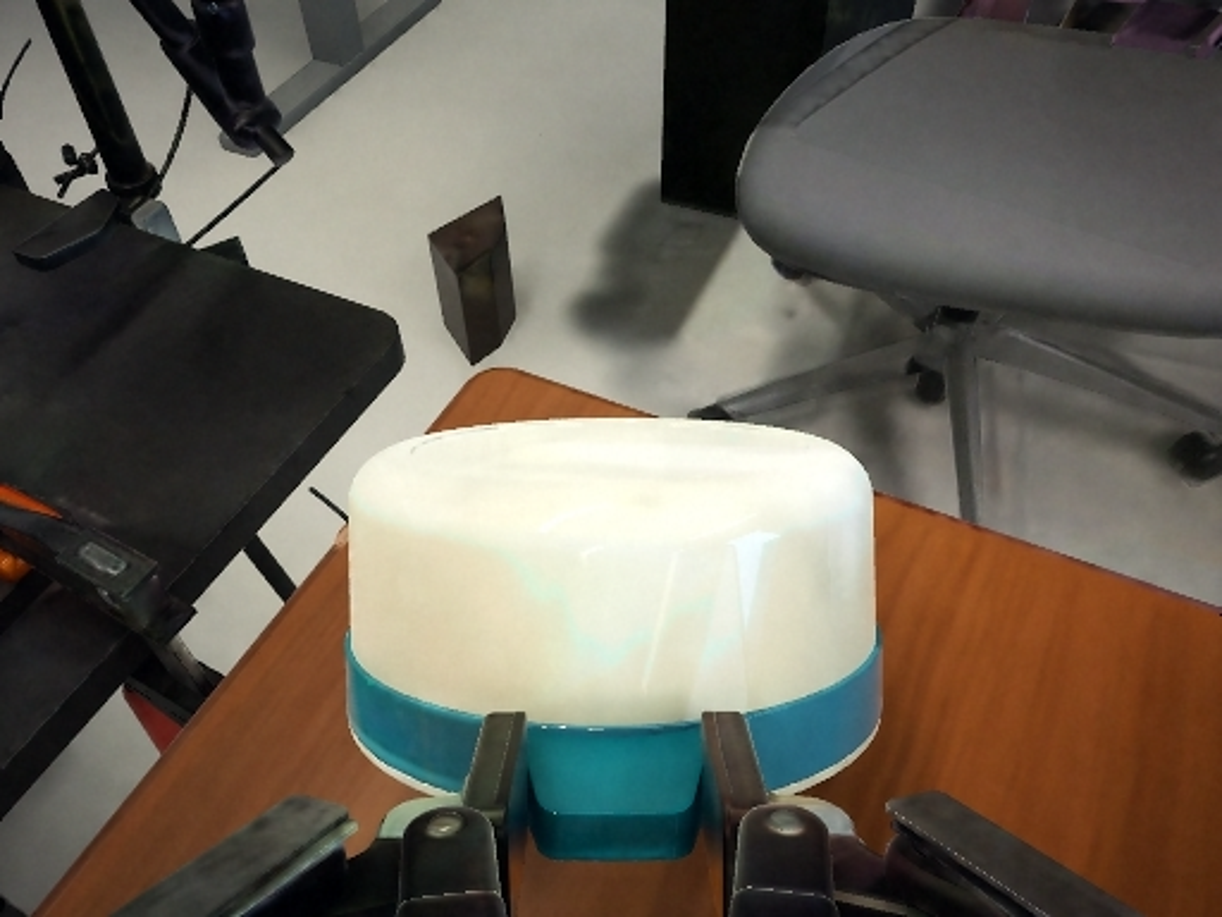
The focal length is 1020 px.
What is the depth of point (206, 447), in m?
0.425
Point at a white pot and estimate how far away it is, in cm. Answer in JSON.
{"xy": [772, 559], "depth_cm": 18.9}
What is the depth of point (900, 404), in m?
1.424
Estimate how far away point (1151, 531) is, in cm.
127.4
